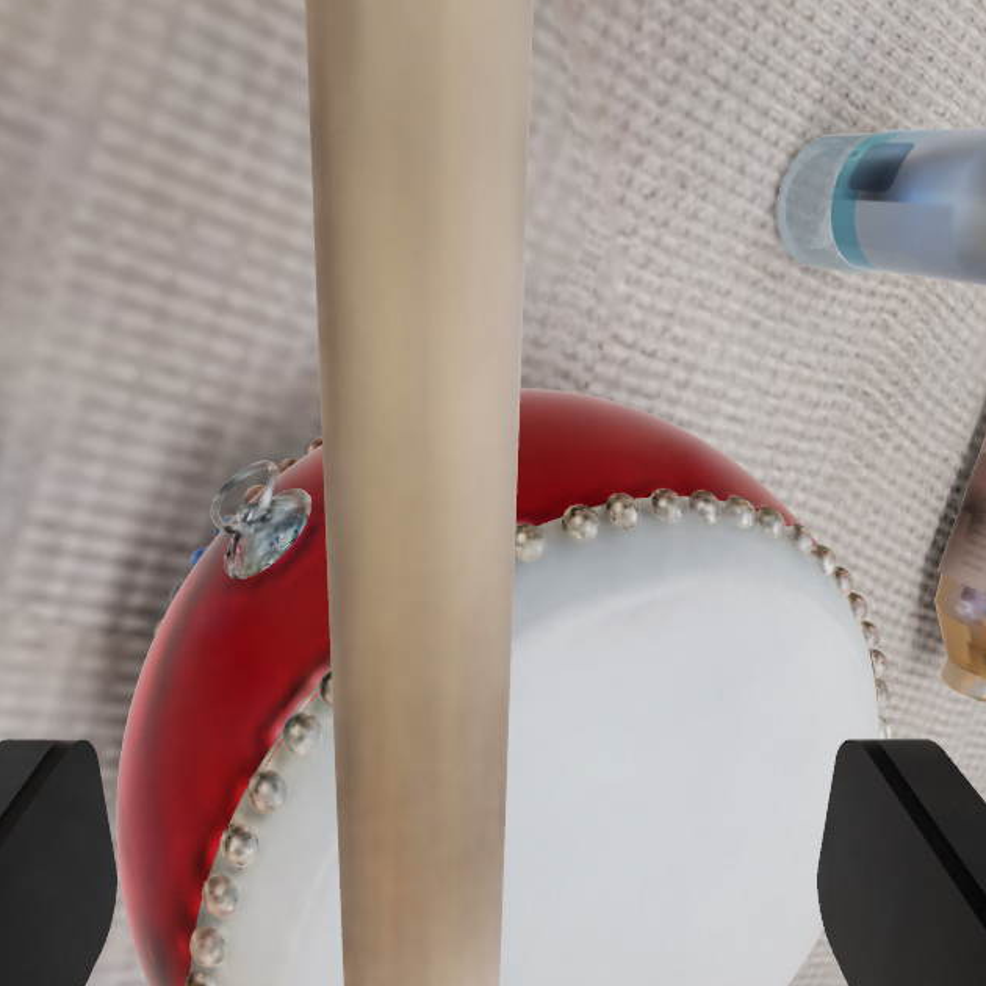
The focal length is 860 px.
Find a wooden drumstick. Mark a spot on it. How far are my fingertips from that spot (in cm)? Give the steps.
Where the fingertips would meet: pixel (467, 817), depth ~ 8.0 cm
Wooden drumstick: pixel (406, 316), depth ~ 5.8 cm
Ahead = object depth - fingertip depth = 5.8 - 8.0 = -2.2 cm
Right of the fingertips ~ -0.4 cm
Down from the fingertips ~ -4.4 cm
Straight-line distance = sqrt(ahead**2 + right**2 + down**2) = sqrt((-2.2)**2 + (-0.4)**2 + (-4.4)**2) = 4.9 cm
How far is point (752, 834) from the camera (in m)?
0.25
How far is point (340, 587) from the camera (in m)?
0.07
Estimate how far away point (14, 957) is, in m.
0.06
